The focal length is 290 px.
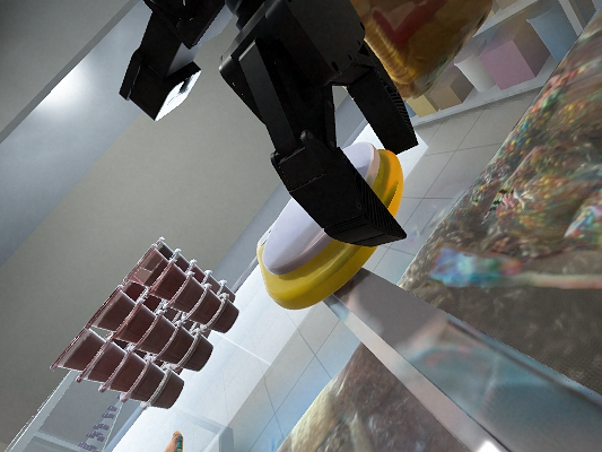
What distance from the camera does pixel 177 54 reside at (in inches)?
7.42

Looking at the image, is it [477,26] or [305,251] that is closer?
[305,251]

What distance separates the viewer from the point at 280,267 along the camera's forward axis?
0.232m

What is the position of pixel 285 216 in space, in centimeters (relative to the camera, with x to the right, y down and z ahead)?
(-1.6, -1.0, 31.0)

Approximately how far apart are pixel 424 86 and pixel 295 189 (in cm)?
26.0

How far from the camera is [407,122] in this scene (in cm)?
24.4

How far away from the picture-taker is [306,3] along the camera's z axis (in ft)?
0.460

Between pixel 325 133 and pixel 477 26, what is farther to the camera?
pixel 477 26

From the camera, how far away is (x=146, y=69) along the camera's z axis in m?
0.198

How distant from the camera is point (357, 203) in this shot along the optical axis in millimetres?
149

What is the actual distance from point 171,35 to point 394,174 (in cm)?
17.0

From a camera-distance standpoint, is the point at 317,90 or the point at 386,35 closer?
the point at 317,90

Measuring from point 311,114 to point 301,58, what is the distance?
0.028 metres

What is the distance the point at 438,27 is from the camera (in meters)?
0.305

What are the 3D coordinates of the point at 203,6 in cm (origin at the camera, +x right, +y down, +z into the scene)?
(-5.1, -11.6, 15.8)

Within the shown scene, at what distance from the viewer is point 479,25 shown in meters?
0.318

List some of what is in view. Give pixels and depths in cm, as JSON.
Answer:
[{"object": "lidded cup", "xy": [107, 367], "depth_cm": 29.3}]

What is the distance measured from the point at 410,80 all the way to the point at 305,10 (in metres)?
0.229
